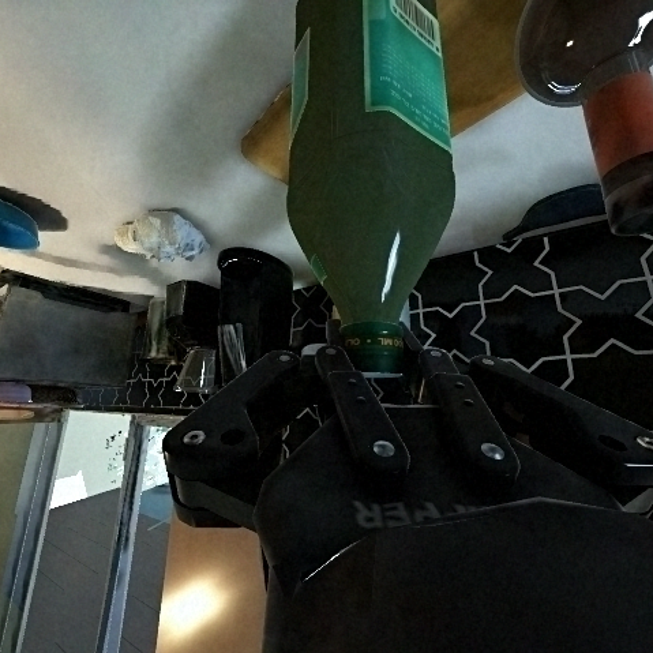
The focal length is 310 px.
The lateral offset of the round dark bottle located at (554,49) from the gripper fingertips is thirteen centimetres right.
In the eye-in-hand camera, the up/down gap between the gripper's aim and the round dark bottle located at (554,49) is sixteen centimetres up.
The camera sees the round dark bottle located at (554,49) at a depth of twenty centimetres.
